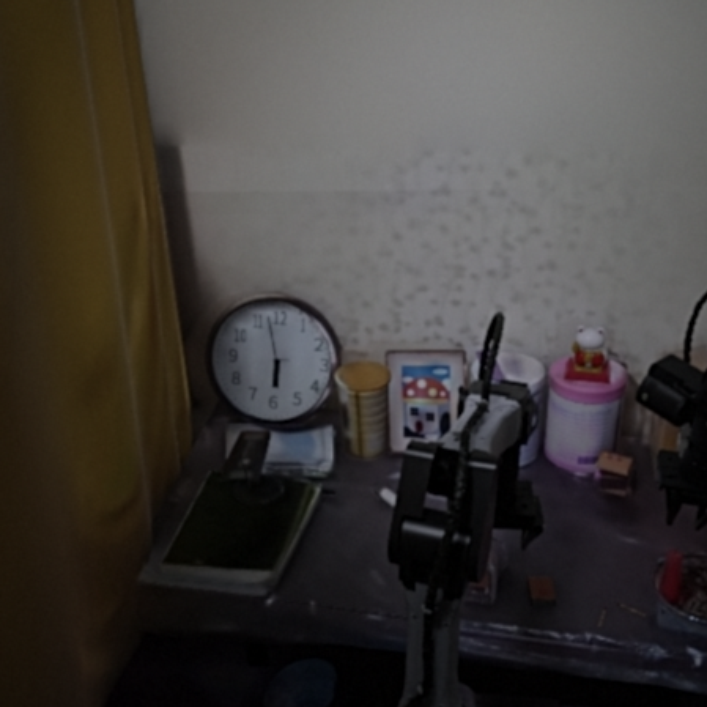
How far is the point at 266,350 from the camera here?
1.754 metres

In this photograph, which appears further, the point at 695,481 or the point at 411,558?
the point at 695,481

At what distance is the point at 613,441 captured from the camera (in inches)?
63.53

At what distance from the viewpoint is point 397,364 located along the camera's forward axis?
1.680 metres

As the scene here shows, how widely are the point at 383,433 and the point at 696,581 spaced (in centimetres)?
59.5

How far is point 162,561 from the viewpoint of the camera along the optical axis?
140.9 centimetres

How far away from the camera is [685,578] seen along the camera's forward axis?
4.338 feet

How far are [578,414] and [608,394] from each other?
0.063m

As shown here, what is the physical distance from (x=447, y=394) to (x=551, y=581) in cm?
43.0

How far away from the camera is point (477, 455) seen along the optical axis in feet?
2.871

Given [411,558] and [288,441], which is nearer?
[411,558]

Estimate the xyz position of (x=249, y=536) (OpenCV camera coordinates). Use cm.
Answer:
(-17.0, 29.9, 145.8)

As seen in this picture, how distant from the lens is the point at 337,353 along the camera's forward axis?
5.657 feet

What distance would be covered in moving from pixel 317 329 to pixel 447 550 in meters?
0.928

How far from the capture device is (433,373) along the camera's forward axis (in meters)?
1.676

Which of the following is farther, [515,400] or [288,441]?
[288,441]

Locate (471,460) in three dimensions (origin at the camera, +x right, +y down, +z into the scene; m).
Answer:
(0.114, 0.103, 0.870)
